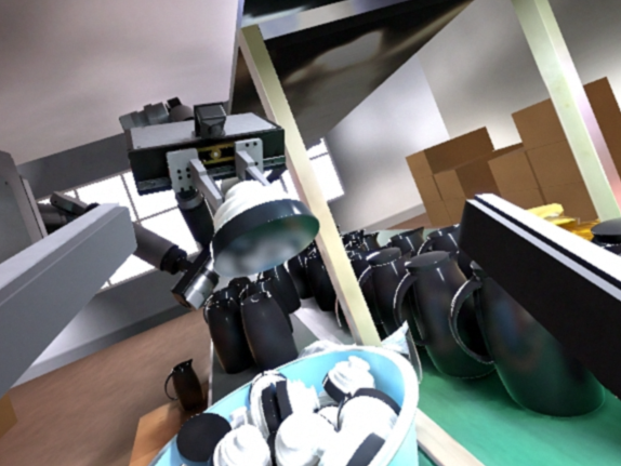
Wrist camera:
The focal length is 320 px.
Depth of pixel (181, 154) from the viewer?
26.3 cm from the camera.
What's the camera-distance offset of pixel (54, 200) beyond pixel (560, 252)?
59.4 cm.
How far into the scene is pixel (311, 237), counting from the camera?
It's roughly 22.9 cm from the lens.
